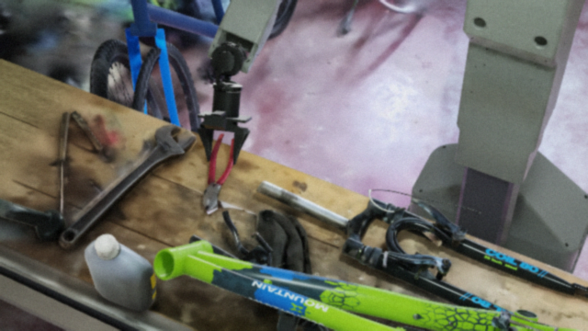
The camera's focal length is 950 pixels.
Q: From this vantage point, how far off is pixel (567, 200)? I need it in centimetres. Format: JSON
A: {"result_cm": 261}
Q: How far away does the grey bottle at (130, 279) sit from the point where this was shot? I need it in centimetres. Format: JSON
A: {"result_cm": 173}
Q: Depth to the red handled pliers at (209, 206), please. I need it in centimetres. Format: JSON
A: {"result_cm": 195}
